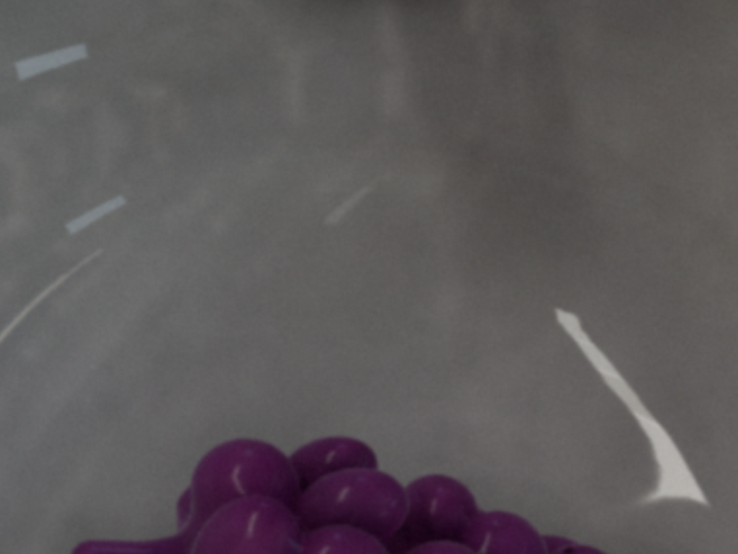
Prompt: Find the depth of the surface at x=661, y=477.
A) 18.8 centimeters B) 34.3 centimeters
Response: B)

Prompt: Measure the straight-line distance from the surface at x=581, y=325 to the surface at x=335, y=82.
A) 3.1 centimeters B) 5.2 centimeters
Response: B)

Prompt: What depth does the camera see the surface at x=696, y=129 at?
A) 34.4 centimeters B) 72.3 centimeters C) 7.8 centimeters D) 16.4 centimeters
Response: A)

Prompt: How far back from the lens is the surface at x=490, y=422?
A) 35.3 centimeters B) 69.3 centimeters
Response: A)

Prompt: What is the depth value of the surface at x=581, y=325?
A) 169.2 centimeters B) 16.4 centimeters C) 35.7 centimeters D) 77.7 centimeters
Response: C)

